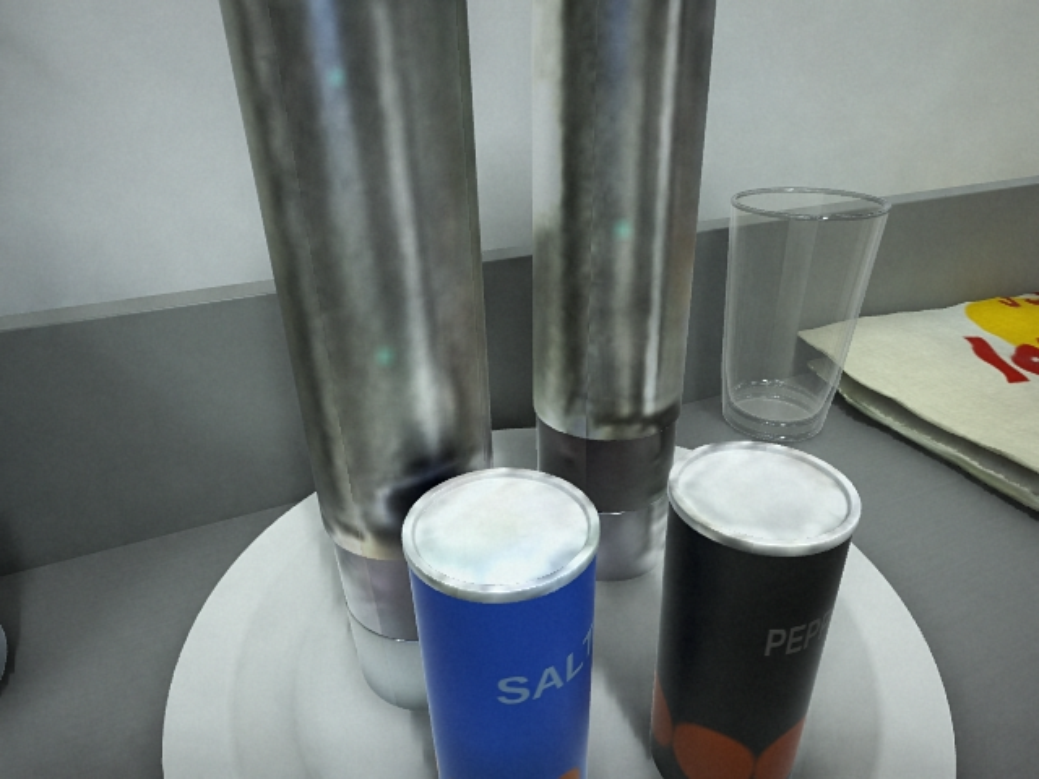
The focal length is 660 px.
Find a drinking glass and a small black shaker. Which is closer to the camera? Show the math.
Drinking glass: at (781, 395), depth ≈ 31.7 cm
Small black shaker: at (728, 523), depth ≈ 13.7 cm
Depths: 13.7 < 31.7
Closer: small black shaker
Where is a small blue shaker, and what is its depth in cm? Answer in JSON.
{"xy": [495, 636], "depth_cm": 12.5}
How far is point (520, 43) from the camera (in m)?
0.275
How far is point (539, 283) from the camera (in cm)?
20.8
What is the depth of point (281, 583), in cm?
23.2
